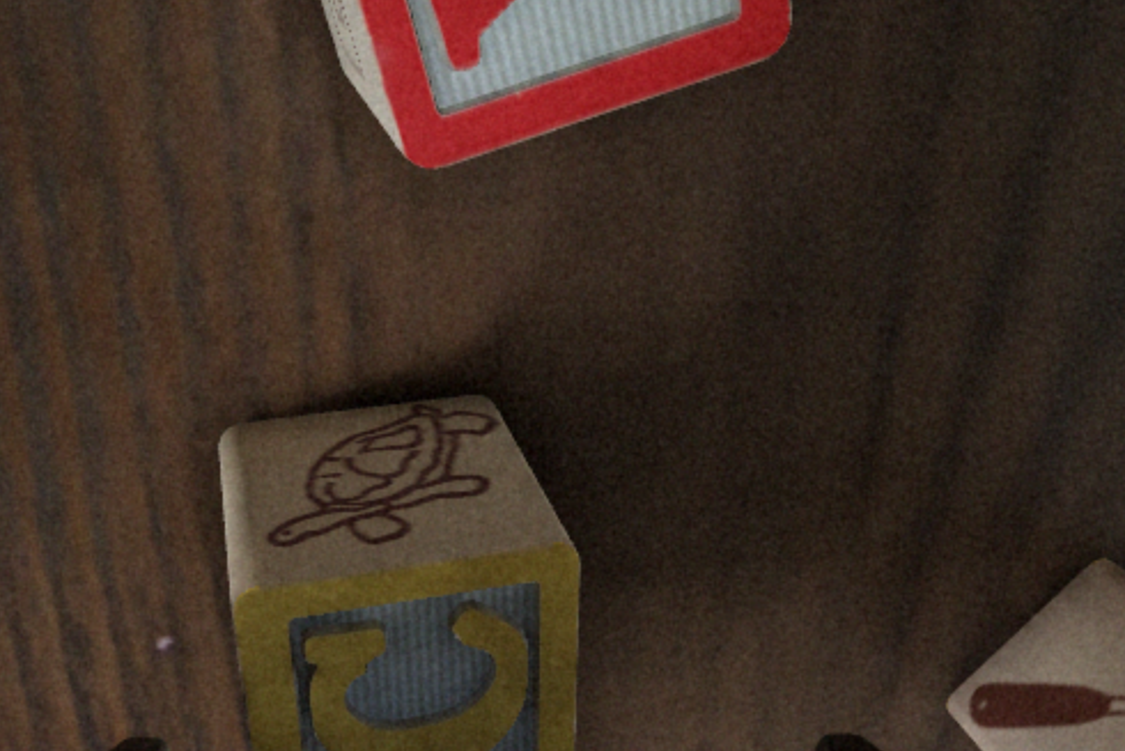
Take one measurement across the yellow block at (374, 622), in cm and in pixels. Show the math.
True span: about 3.0 cm
Edges: (234, 640), (578, 597)
Span in the image = sqrt((578 - 234)^2 + (640 - 597)^2) = 347 px
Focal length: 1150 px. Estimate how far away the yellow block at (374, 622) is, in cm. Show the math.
Depth = focal length * true span / span in the image = 1150 * 3.0 / 347 = 9.9 cm
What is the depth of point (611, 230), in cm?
12.0
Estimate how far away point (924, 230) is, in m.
0.128
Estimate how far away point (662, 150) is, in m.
0.117
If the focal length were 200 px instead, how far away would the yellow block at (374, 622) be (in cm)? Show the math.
Depth = focal length * true span / span in the image = 200 * 3.0 / 347 = 1.7 cm
